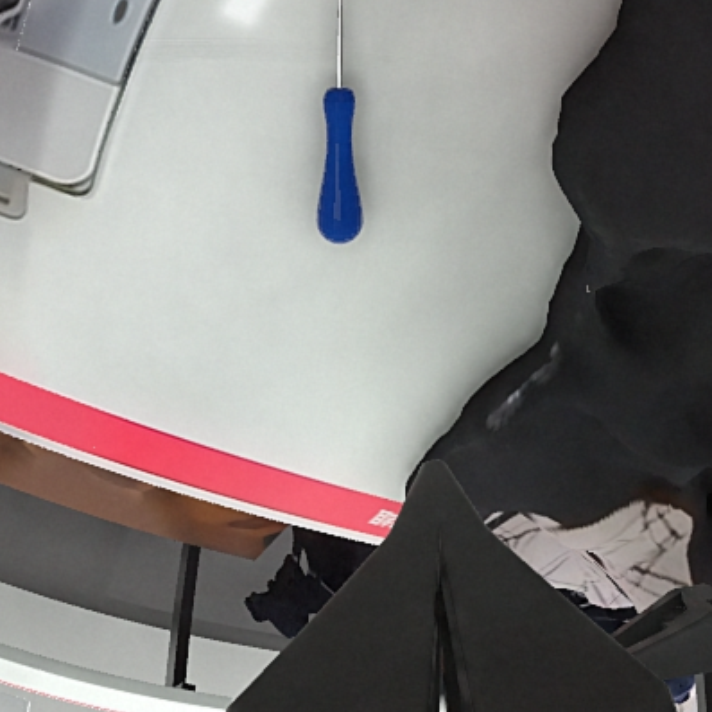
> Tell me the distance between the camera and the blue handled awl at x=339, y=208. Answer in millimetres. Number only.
229
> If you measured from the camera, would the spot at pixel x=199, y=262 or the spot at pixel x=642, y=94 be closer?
spot at pixel x=642, y=94
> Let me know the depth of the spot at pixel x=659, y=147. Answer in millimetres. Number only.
160
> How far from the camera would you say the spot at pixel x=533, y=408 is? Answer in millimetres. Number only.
262
